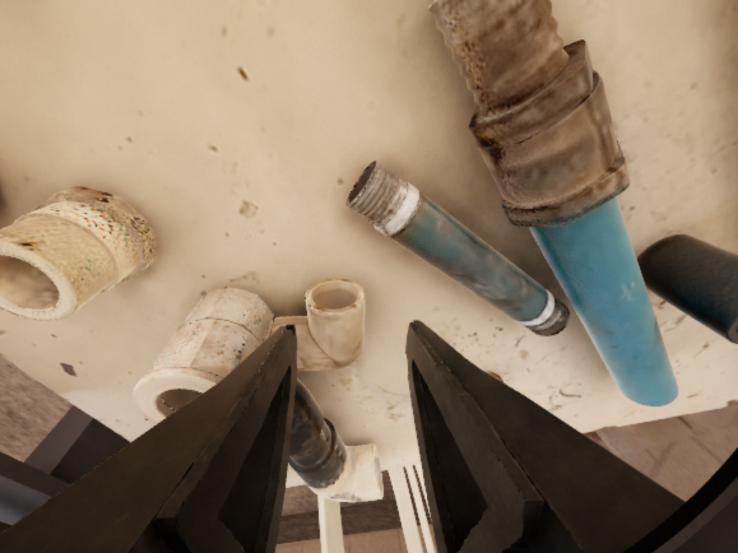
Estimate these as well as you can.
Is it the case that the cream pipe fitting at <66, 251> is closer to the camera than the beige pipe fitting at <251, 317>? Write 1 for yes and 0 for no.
1
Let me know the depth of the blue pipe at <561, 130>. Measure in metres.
0.076
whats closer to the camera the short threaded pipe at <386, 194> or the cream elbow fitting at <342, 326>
short threaded pipe
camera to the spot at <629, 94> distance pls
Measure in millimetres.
106
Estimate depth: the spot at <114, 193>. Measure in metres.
0.106
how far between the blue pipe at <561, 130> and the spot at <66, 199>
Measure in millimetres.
166
